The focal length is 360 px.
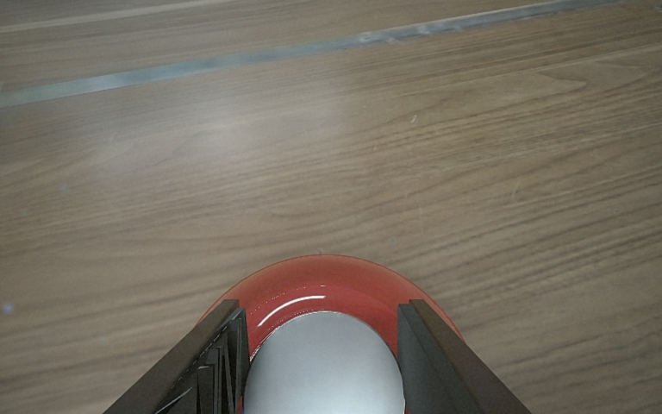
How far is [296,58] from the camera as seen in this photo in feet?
1.02

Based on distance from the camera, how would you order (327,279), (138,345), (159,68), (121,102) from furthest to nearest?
(159,68) → (121,102) → (138,345) → (327,279)

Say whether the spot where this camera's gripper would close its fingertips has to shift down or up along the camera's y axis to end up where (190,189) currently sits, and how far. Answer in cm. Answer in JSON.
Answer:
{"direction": "up", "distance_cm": 4.5}

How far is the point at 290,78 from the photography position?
29.8 centimetres

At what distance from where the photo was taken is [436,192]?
0.24m

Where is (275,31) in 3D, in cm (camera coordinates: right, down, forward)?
(-5.1, -16.2, 33.1)

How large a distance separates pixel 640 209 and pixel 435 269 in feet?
0.48

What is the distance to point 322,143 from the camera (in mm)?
262

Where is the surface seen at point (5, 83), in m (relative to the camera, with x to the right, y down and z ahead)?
(-0.267, -0.101, 0.294)

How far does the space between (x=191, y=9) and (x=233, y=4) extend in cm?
4.0

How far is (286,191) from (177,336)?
10.7 cm

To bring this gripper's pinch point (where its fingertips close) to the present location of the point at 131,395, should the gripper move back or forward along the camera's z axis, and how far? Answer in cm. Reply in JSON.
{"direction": "back", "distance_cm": 4.0}

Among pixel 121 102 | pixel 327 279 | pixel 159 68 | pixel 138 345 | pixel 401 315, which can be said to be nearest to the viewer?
pixel 401 315

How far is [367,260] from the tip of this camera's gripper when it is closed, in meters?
0.13

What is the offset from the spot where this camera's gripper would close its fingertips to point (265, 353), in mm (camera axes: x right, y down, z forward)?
(-14, 2, -4)

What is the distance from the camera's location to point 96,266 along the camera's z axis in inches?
8.36

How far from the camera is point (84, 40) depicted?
0.32 metres

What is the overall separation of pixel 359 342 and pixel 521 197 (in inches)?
7.71

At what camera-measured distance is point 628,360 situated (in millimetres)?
186

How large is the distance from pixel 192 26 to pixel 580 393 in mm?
396

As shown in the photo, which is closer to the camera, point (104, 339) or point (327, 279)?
point (327, 279)

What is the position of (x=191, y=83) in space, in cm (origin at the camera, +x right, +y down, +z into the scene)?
(-11.4, -10.2, 29.5)

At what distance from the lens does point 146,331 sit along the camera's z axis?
7.61 inches

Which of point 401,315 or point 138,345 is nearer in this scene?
point 401,315

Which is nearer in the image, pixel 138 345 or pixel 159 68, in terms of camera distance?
pixel 138 345

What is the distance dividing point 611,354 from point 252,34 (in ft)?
1.15

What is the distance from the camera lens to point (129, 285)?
8.13 inches
